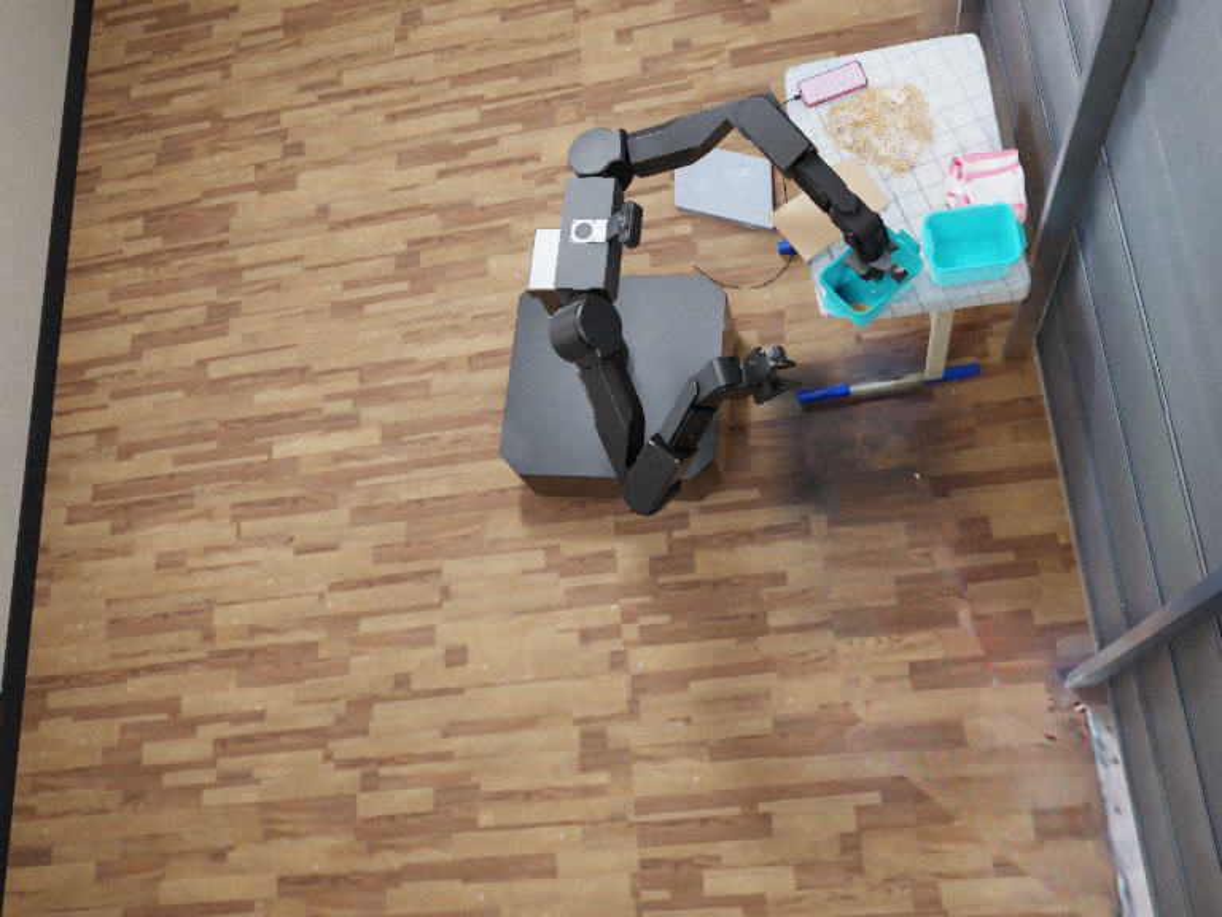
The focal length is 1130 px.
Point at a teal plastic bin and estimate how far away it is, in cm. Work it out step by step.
Pixel: (977, 234)
Edges: (922, 251), (1024, 235)
Size in pixels = √((1024 - 922)² + (251 - 235)²) = 103 px
True size ≈ 21.7 cm
Depth = focal length × true size / size in pixels = 1130 × 21.7 / 103 = 238.1 cm
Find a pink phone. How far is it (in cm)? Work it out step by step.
Pixel: (840, 80)
Edges: (800, 96), (863, 72)
Size in pixels = √((863 - 800)² + (96 - 72)²) = 67 px
True size ≈ 15.6 cm
Depth = focal length × true size / size in pixels = 1130 × 15.6 / 67 = 263.1 cm
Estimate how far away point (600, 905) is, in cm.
295.3
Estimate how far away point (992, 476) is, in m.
3.086
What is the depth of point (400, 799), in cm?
314.8
